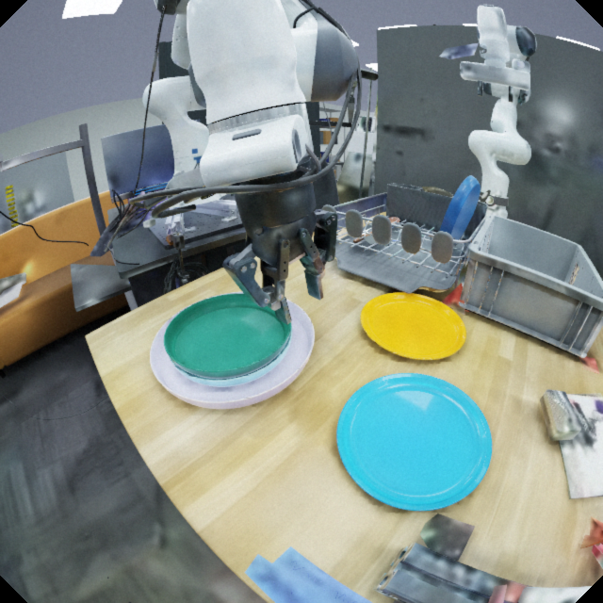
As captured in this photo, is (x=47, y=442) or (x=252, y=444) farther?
(x=47, y=442)

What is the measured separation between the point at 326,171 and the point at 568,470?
42.0 cm

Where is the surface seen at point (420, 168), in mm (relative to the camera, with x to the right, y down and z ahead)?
(667, -746, 1351)

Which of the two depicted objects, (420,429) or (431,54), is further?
(431,54)

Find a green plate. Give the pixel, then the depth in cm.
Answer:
[229,334], 40.1 cm

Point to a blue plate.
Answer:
[401, 441]

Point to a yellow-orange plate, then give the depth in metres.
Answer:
(441, 333), 0.409 metres

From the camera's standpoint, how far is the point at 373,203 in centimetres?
76.2

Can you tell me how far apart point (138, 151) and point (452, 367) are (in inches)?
54.76

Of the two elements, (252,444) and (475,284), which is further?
(475,284)

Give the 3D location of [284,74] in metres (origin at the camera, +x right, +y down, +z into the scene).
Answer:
(-0.013, -0.173, 0.165)

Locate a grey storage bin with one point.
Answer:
(544, 297)

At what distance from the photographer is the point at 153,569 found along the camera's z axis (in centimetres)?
51.4

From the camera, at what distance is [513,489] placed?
0.609 ft

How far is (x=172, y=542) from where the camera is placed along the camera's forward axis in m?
0.62

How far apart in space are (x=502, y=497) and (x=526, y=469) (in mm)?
49

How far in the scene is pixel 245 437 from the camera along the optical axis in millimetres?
277

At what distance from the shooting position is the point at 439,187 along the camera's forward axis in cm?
133.0

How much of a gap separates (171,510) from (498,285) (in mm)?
1145

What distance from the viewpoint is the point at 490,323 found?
0.42 m

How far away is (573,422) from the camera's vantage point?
20.3cm
